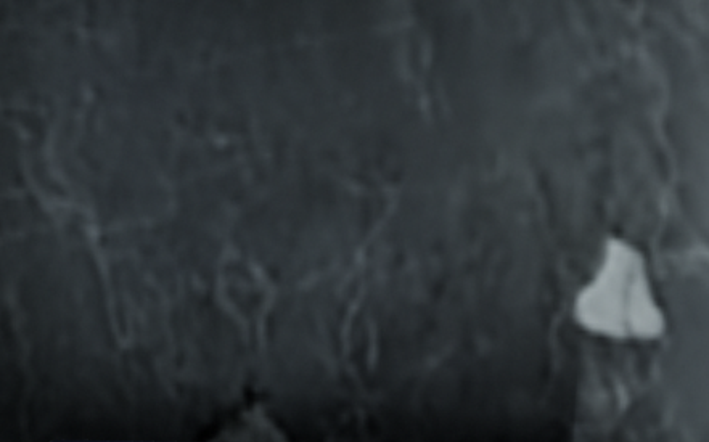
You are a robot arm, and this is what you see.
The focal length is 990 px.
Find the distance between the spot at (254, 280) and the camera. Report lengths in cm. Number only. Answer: 10.2
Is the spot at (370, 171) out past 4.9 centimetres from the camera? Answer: yes
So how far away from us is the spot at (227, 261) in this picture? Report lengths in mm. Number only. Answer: 102
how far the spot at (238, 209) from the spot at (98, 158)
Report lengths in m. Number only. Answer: 0.015
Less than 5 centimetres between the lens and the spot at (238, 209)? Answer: no
